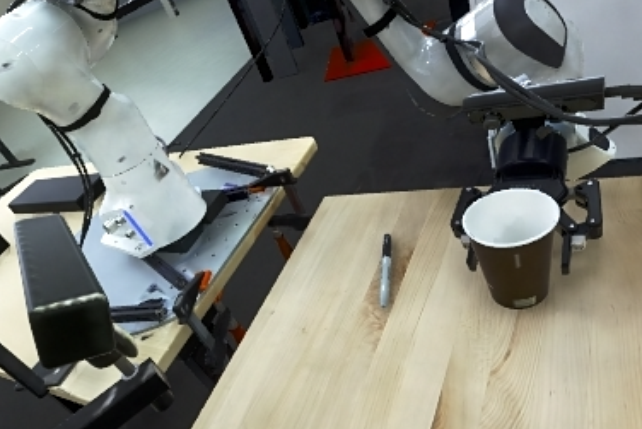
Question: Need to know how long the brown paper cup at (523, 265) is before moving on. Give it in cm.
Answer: 12.6 cm

